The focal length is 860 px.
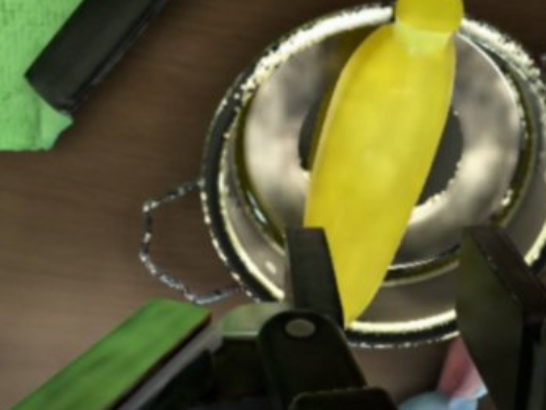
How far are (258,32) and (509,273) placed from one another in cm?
12.3

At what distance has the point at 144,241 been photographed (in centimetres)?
24.6

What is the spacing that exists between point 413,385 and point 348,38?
122mm

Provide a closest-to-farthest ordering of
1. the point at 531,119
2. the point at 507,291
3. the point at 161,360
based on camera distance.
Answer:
1. the point at 161,360
2. the point at 507,291
3. the point at 531,119

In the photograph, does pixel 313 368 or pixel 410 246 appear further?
pixel 410 246

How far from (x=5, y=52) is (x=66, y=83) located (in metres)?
0.021

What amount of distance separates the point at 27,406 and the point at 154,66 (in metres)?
0.165

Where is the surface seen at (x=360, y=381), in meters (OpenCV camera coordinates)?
(0.011, 0.022, 0.110)

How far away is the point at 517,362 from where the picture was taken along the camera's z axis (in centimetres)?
13.6

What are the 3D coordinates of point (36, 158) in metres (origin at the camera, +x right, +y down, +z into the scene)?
(-0.073, -0.014, 0.263)

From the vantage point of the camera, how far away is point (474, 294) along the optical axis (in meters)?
0.158

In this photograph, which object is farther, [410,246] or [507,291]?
[410,246]

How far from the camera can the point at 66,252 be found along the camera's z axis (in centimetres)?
27.8

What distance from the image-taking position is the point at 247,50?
0.246m

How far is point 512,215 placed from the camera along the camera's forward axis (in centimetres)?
26.0

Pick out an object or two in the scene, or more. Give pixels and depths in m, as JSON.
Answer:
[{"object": "yellow banana", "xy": [415, 69], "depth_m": 0.209}]

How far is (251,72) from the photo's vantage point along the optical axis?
0.712 feet

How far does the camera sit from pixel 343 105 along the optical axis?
225mm
